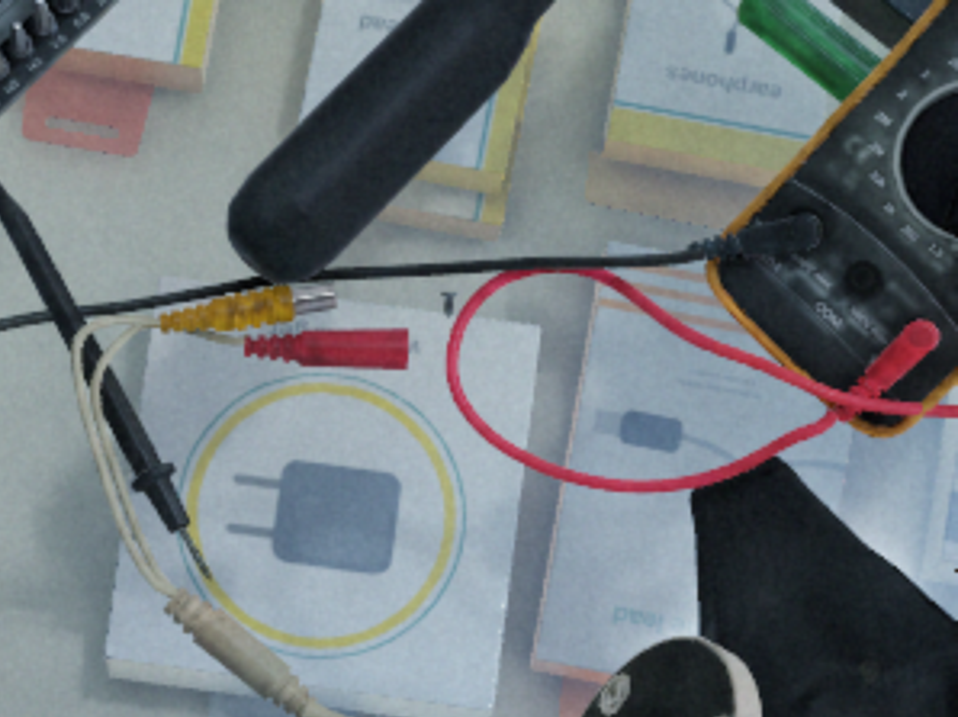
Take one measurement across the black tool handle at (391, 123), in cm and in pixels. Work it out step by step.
Actual span ~ 3.0 cm
Opposite edges: (345, 77), (428, 160)
Span in pixels = sqrt((428 - 345)**2 + (160 - 77)**2) = 117 px
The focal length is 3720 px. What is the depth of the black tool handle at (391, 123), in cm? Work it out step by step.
Depth = focal length * actual span / span in pixels = 3720 * 3.0 / 117 = 95.4 cm
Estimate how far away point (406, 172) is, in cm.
95.5
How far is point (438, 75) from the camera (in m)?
0.950
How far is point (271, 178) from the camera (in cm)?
94.8
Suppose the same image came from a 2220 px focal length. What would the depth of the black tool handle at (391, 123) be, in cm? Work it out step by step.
Depth = focal length * actual span / span in pixels = 2220 * 3.0 / 117 = 56.9 cm
